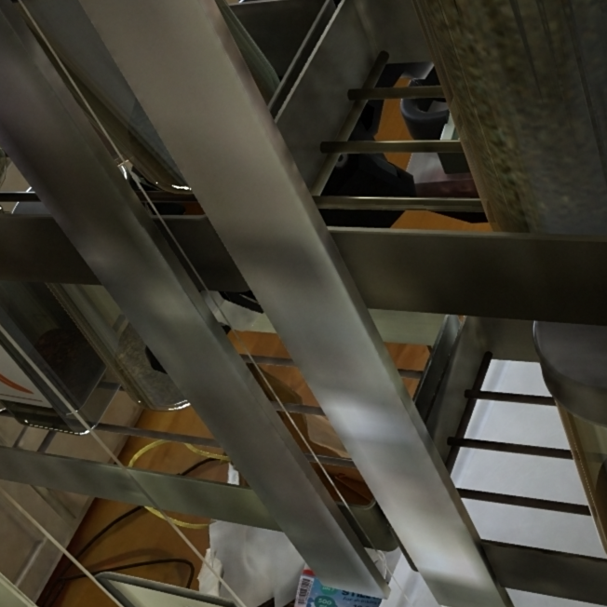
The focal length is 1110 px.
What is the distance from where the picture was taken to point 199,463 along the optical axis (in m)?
2.276

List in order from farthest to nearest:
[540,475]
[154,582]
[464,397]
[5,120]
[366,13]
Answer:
[540,475], [154,582], [464,397], [366,13], [5,120]

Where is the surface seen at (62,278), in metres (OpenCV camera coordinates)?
(-0.063, -0.006, 0.289)

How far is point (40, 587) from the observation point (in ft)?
7.235

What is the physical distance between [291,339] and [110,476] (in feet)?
0.499

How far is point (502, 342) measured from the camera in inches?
14.93

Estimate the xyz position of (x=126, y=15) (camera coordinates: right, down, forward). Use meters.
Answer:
(-0.031, -0.050, 0.193)

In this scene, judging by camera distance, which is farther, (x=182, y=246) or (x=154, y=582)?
(x=154, y=582)

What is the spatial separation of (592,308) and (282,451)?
118 mm

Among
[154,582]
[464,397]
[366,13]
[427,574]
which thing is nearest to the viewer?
[366,13]

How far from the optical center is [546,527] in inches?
32.48

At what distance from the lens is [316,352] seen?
25.7cm

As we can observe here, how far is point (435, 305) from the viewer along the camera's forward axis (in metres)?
0.233

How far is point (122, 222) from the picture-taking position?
0.245 meters

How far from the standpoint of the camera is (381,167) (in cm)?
32.5

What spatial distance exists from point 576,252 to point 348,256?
0.049m

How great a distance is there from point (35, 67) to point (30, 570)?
208.4 centimetres

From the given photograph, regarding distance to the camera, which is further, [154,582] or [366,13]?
[154,582]

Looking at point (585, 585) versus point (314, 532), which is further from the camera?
point (314, 532)

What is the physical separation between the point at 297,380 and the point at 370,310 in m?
1.952

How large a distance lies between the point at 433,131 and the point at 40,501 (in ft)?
4.076

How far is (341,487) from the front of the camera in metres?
1.448

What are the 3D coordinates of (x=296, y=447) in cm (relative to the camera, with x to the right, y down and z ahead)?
(-0.2, 4.0, 30.7)
